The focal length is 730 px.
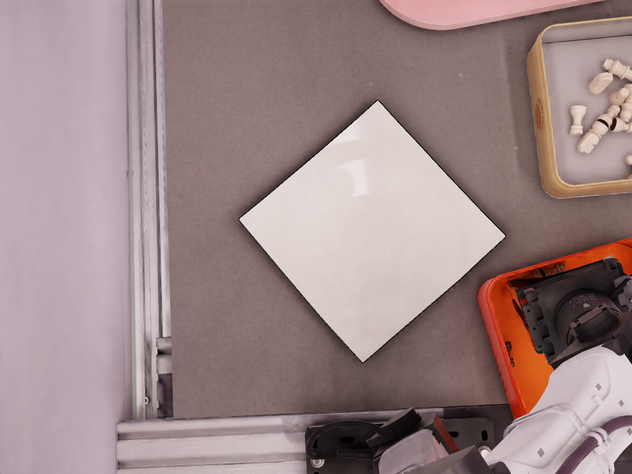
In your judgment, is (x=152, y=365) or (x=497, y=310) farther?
(x=152, y=365)

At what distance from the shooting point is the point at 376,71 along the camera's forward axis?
0.861 m

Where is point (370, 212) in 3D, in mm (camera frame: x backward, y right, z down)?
(-831, 62, -28)

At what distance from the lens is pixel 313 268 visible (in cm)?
81.8

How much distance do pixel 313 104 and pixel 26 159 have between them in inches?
13.84

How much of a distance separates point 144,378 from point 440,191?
1.333 ft

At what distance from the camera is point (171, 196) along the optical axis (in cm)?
85.1

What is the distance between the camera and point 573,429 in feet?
1.438

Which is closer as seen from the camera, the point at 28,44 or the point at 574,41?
the point at 28,44

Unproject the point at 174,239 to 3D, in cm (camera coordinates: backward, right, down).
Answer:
(-84.4, -16.3, 0.2)

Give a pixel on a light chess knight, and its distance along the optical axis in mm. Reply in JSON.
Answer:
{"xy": [600, 128], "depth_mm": 816}

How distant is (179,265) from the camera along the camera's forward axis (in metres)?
0.840

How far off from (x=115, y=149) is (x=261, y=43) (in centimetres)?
21.4

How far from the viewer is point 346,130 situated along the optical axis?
833 mm

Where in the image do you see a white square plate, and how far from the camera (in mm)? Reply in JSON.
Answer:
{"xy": [424, 232], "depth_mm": 821}

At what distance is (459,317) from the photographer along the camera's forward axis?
817 millimetres

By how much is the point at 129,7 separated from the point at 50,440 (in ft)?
1.807

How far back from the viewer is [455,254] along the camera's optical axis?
810 millimetres

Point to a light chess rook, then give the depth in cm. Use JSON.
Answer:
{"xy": [575, 128], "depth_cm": 82.2}
